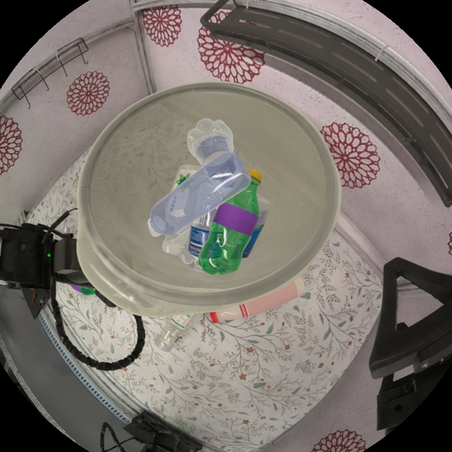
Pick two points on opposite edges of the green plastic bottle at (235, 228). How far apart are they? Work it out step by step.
Actual span ≈ 5.8 cm
Edge pixels: (213, 220), (251, 235)
Span in pixels = sqrt((251 - 213)^2 + (235 - 220)^2) = 41 px
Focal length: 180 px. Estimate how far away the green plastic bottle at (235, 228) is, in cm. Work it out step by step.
Distance = focal length * actual span / span in pixels = 180 * 5.8 / 41 = 25.5 cm
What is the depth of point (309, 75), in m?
0.24
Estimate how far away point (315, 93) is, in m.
0.26
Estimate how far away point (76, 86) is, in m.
0.33
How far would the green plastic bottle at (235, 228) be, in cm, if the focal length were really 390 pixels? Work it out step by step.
Distance = focal length * actual span / span in pixels = 390 * 5.8 / 41 = 55.2 cm
